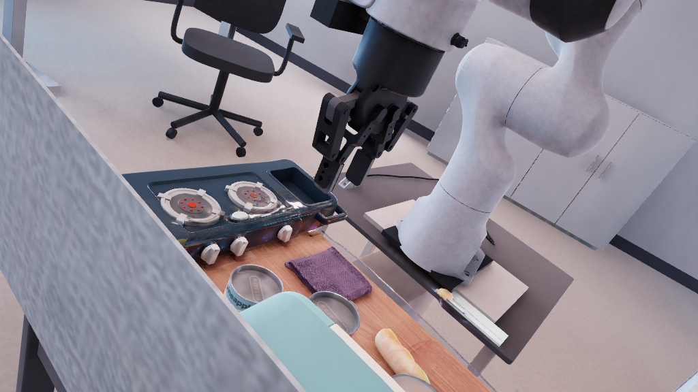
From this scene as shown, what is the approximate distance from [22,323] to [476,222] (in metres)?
1.202

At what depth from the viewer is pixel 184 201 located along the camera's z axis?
62.4 centimetres

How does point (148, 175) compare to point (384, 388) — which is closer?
point (384, 388)

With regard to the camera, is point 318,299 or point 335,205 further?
point 335,205

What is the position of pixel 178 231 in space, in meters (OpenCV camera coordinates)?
(-0.219, 0.046, 0.570)

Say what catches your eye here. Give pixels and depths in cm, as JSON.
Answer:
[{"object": "purple rag", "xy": [317, 273], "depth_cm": 66.5}, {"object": "bread", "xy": [392, 356], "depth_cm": 57.8}]

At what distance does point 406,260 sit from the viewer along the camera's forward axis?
0.839 meters

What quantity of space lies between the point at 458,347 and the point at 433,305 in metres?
0.229

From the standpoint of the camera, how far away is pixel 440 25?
363 millimetres

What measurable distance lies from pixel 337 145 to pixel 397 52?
0.318 ft

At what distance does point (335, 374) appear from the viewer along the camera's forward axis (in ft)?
1.122

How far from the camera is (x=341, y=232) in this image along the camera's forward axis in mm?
2226

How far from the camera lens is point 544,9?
37.9cm

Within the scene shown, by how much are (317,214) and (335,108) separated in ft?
1.287

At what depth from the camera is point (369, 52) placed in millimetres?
391

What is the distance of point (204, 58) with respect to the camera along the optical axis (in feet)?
7.110

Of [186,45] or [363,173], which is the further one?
[186,45]

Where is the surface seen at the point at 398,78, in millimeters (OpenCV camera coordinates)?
(43, -103, 388)
